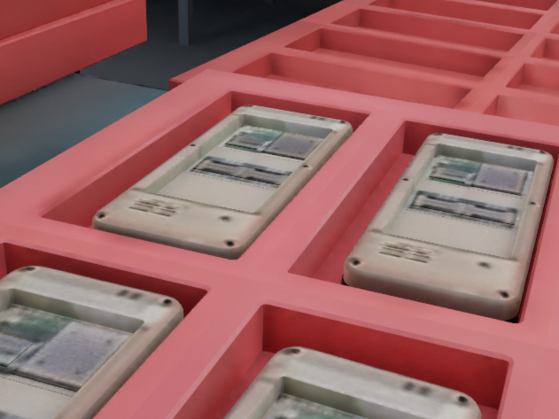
Input: Need the closer of pixel column 141, row 391 and pixel column 453, row 48 to the camera.
Output: pixel column 141, row 391
Input: What is the depth value of pixel column 433, row 334 in inches?
Output: 7.7 inches
Input: Using depth, how far is pixel column 424, row 288 from pixel column 115, row 399 in inches?
Output: 3.4 inches
Input: Estimate depth: pixel column 137, row 150. Answer in inches.
Output: 11.4 inches
Input: whether pixel column 115, row 399 is farther from the viewer than pixel column 336, row 319
Output: no
Input: Can you tell if pixel column 424, row 288 is more than 21 inches away from the camera?
Output: no
Input: How far apart, point to point, are pixel column 137, row 150 and pixel column 433, row 334 in inches?
Output: 5.4 inches
